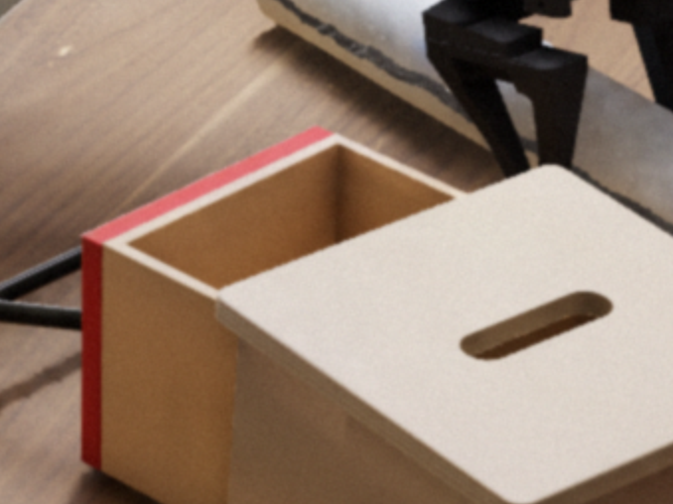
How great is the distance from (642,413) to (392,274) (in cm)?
10.7

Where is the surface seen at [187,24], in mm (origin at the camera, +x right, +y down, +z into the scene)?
(-59, -90, 2004)

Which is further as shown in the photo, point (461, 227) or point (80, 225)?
point (80, 225)

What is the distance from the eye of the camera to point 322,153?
174.2 cm

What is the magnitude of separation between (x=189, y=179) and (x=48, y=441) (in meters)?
0.187

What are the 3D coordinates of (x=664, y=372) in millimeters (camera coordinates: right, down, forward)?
(103, 38, 1601)

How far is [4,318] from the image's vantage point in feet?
5.703

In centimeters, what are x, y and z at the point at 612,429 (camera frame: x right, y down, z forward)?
(8.5, 5.5, 157.1)

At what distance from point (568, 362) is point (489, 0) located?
0.933ft

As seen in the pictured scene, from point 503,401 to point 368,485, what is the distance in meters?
0.054

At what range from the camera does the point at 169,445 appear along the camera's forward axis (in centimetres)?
169.1

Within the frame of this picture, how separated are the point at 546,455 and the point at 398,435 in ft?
0.155

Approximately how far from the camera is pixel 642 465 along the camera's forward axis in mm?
1562

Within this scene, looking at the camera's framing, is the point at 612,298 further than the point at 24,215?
No

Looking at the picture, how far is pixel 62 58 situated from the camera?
197.4cm

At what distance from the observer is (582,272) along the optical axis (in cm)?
164.9

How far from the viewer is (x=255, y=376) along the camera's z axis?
5.353 feet

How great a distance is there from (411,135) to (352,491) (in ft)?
1.159

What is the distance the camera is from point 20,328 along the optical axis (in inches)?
71.09

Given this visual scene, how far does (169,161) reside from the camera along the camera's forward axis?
1.912 metres

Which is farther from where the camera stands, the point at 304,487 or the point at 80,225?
the point at 80,225
